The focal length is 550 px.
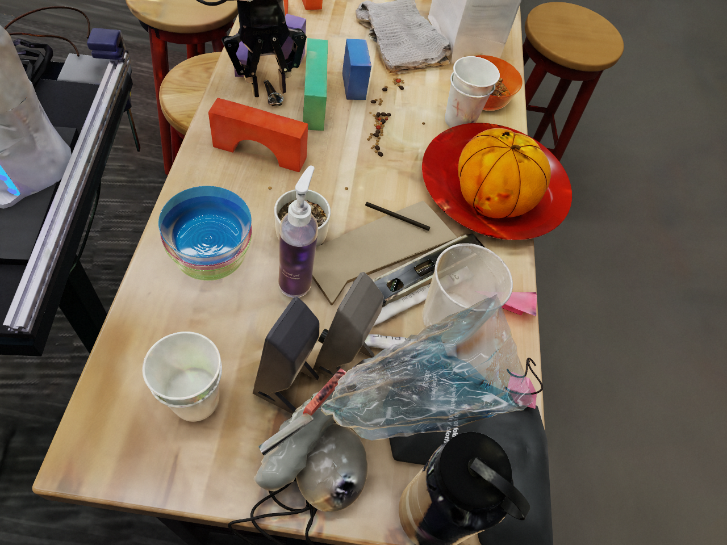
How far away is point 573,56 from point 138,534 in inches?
74.56

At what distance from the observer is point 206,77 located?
145.9 centimetres

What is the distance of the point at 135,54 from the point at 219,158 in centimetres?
186.1

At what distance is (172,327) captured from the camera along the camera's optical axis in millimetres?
729

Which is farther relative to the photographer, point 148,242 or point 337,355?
point 148,242

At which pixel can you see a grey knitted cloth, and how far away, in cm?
(396, 30), 109.5 cm

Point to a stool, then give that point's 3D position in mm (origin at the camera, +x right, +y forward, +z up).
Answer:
(569, 51), at (661, 1775, 710)

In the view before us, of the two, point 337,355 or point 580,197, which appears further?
point 580,197

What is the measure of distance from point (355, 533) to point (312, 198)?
17.96 inches

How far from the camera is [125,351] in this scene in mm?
704

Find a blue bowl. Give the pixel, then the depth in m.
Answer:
(195, 215), 0.784 m

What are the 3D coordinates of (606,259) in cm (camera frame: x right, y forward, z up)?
(96.1, 218.4, 5.3)

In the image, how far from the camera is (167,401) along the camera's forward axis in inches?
23.49

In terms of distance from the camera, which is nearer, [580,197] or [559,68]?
[559,68]

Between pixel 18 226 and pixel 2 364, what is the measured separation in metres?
1.07

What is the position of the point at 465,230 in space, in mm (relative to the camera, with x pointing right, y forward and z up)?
(163, 881, 67)

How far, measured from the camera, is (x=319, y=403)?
568mm

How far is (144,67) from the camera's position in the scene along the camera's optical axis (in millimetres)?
2380

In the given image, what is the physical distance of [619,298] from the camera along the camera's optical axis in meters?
2.09

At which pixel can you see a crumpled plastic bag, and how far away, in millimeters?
(480, 384), 552 millimeters

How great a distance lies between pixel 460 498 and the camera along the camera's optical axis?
46.5 centimetres
